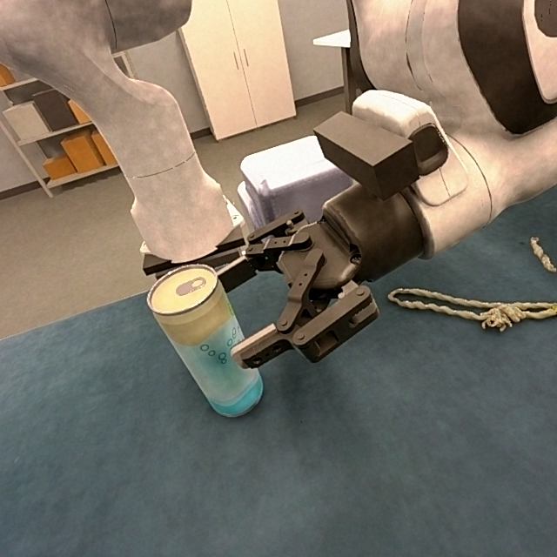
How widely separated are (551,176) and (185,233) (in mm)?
439

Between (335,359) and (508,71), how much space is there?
26.6cm

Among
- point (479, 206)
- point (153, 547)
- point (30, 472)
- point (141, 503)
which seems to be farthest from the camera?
point (30, 472)

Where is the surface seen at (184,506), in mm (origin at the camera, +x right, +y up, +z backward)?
(-76, -185, -273)

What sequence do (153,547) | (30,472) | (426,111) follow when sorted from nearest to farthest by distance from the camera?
1. (426,111)
2. (153,547)
3. (30,472)

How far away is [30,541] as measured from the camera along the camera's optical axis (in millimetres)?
276

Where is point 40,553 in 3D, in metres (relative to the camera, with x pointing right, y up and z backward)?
(-0.190, -0.220, -0.268)

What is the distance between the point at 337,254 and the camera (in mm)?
251

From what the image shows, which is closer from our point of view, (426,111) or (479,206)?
(426,111)

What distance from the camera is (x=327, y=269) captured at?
0.806 feet

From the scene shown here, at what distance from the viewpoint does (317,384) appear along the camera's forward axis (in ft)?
1.087

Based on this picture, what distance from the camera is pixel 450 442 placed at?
0.267m

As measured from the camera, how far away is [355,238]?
0.234m

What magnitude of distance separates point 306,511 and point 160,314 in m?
0.183

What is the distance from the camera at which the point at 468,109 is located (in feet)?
0.722

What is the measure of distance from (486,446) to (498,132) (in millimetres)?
229

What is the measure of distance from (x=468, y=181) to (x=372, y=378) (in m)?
0.194

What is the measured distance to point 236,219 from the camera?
591 millimetres

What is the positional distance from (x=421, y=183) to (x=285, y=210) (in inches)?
19.17

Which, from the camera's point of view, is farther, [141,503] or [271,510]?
[141,503]

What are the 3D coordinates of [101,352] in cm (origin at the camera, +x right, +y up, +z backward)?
(-22.7, -9.5, -43.0)

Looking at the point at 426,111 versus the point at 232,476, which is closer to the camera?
the point at 426,111

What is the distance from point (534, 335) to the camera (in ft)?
1.058
